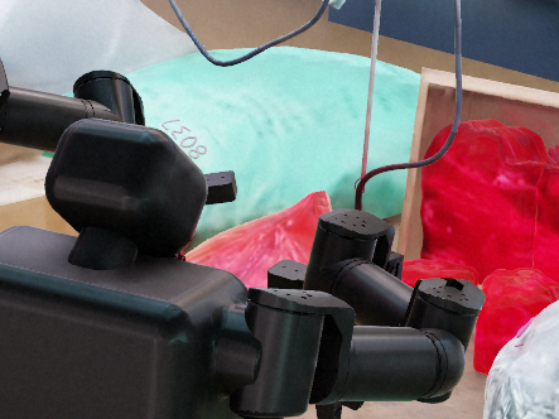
farther item, the surface at 47,110 vs the surface at 246,193 = The surface at 246,193.
the surface at 289,224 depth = 13.6ft.
viewer distance to the surface at 444,224 = 14.1ft.
the surface at 497,145 depth estimate = 13.9ft.
distance between the surface at 497,145 and the surface at 246,193 = 1.3ft.
distance from camera to the surface at 198,81 = 14.8ft.
camera range to the surface at 360,187 = 12.4ft.
